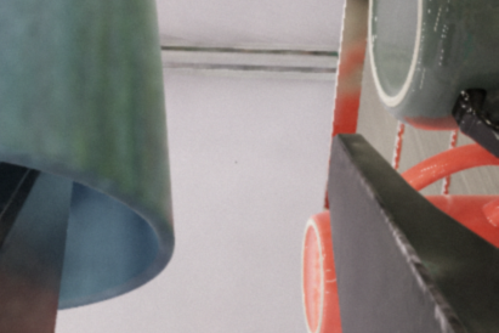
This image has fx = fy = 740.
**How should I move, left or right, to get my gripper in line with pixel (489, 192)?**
Going by the photo, right.

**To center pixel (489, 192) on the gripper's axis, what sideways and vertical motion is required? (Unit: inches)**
Aligning the claw with pixel (489, 192) in gripper coordinates takes 7.3 inches right and 5.4 inches down.

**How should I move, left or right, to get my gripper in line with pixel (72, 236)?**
Going by the photo, left.

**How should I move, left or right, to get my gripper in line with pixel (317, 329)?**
Going by the photo, right.

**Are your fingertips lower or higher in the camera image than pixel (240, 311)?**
The fingertips are higher in the camera image.

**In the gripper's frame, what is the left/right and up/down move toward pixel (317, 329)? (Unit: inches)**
To center pixel (317, 329) on the tool axis, the gripper moves 2.2 inches right and 5.5 inches down.

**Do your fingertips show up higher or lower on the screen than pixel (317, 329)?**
In the camera image, the fingertips appear higher than pixel (317, 329).

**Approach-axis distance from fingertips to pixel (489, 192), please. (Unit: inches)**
11.7 inches forward.

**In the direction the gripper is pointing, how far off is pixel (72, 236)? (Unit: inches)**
It's 0.5 inches.

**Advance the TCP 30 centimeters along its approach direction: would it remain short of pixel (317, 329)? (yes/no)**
no

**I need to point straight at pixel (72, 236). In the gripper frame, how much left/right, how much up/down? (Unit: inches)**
It's 1.1 inches left and 0.5 inches down in the gripper's frame.

